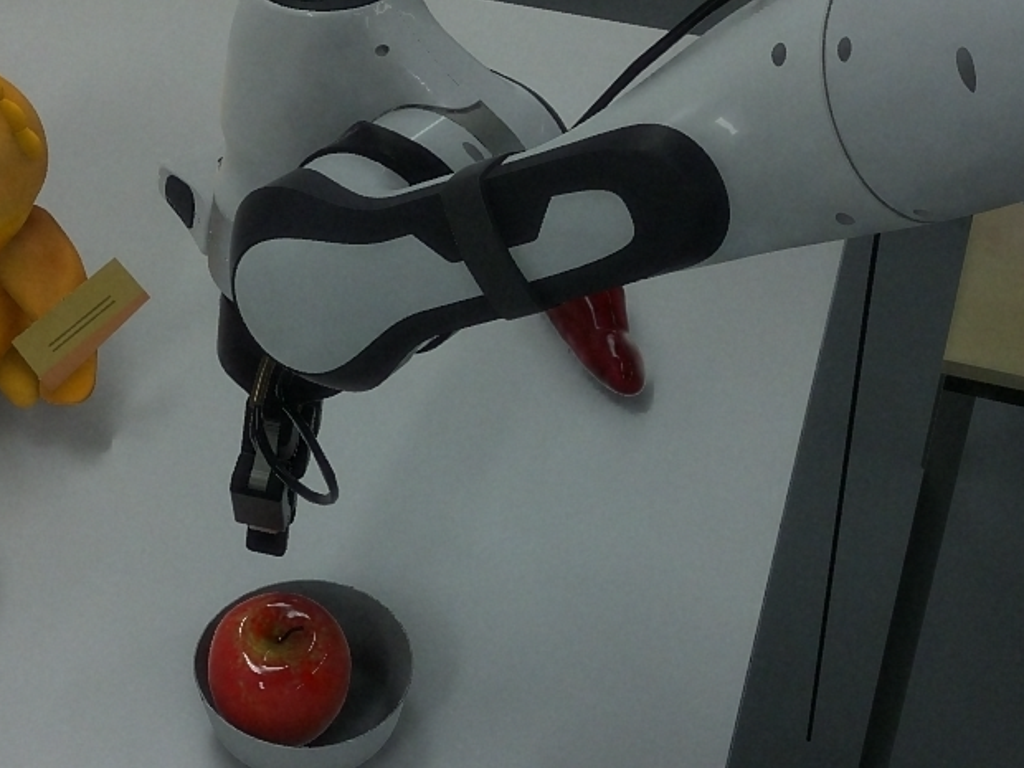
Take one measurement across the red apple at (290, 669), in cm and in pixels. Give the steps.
Real span ≈ 7.6 cm
Edge pixels: (210, 650), (348, 684)
Apparent span = sqrt((348 - 210)^2 + (684 - 650)^2) = 142 px
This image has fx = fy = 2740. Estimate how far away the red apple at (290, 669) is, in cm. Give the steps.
Distance from the camera = focal length * real span / apparent span = 2740 * 7.6 / 142 = 146.6 cm
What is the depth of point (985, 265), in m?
1.88
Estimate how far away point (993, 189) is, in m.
1.02
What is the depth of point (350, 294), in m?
1.16
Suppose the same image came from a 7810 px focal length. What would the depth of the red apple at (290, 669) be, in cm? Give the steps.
Distance from the camera = focal length * real span / apparent span = 7810 * 7.6 / 142 = 418.0 cm
